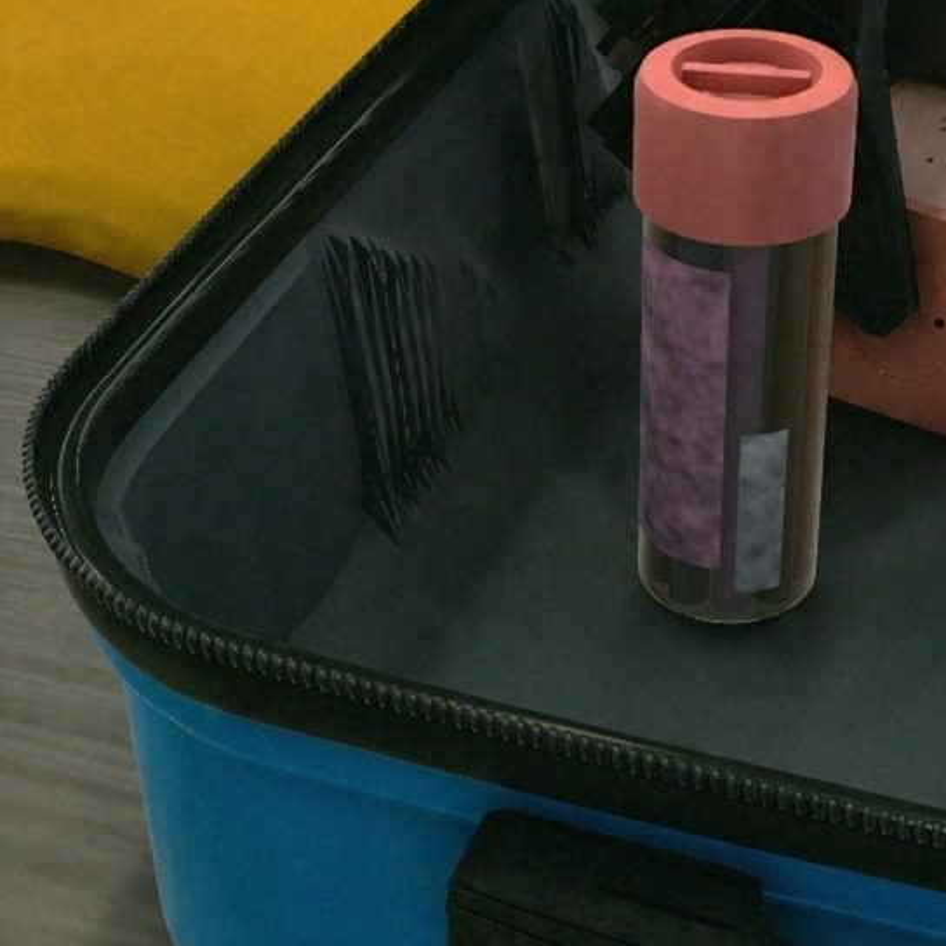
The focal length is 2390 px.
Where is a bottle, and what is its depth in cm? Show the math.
Position in the image: (745, 541)
Opposite edges: (640, 417), (825, 424)
Size in pixels = √((825 − 640)² + (424 − 417)²) = 185 px
Physical size ≈ 3.9 cm
Depth = focal length × physical size ÷ size in pixels = 2390 × 3.9 ÷ 185 = 50.4 cm
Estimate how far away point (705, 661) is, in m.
0.506
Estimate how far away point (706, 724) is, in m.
0.486
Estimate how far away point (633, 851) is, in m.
0.348
